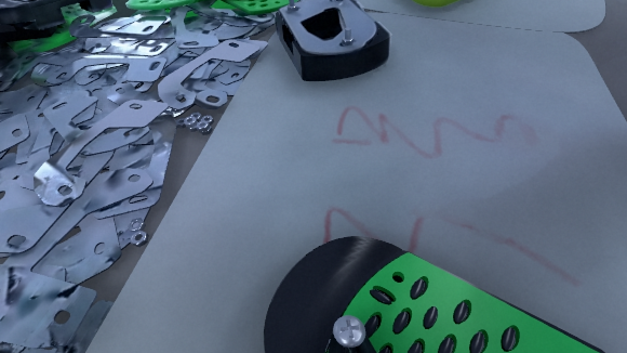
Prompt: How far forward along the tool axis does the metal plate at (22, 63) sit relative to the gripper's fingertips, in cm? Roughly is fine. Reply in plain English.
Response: Counting only the direction the gripper points, the metal plate at (22, 63) is ahead of the jaw tips by 22 cm.

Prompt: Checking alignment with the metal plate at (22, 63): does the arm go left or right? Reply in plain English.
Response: The lateral correction needed for the metal plate at (22, 63) is to the left.

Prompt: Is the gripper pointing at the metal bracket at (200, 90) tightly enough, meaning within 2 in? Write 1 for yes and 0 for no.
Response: 0

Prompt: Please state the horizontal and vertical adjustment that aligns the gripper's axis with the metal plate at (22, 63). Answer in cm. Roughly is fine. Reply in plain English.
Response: In the tool frame, pointing the fingers straight at the metal plate at (22, 63) calls for a shift of 24 cm left and 5 cm up.

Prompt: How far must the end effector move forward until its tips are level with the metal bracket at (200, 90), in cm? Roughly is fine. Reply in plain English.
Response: The gripper's remaining advance to be level with the metal bracket at (200, 90) is 17 cm.

